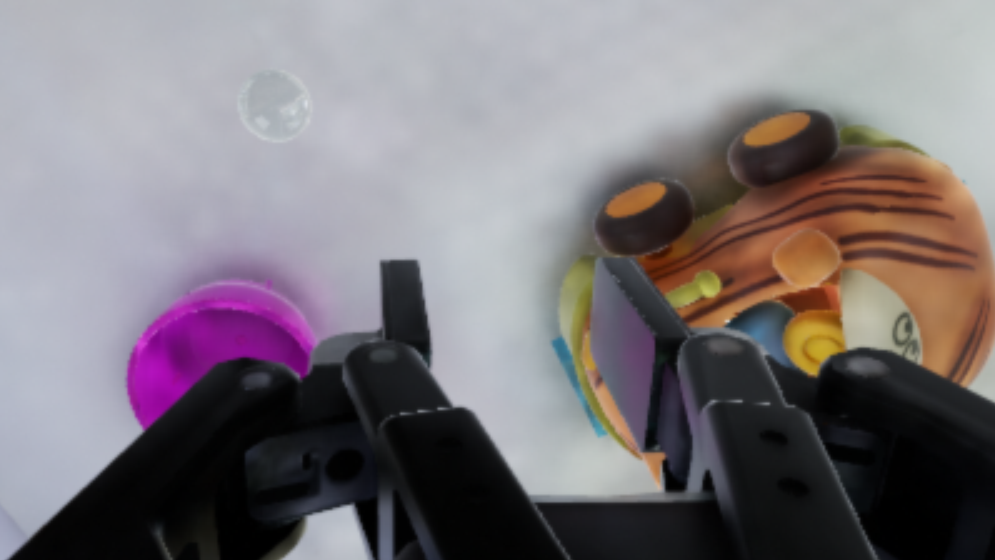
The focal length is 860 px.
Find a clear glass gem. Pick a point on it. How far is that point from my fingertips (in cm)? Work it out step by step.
Where the fingertips would meet: at (503, 303), depth ≈ 17.4 cm
Clear glass gem: at (276, 103), depth ≈ 25.0 cm
Ahead = object depth - fingertip depth = 25.0 - 17.4 = 7.6 cm
Right of the fingertips ≈ -5.5 cm
Down from the fingertips ≈ -5.7 cm
Total distance = sqrt(ahead^2 + right^2 + down^2) = sqrt(7.6^2 + (-5.5)^2 + (-5.7)^2) = 11.0 cm
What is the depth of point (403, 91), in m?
0.258
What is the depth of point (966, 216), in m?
0.225
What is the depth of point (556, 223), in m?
0.276
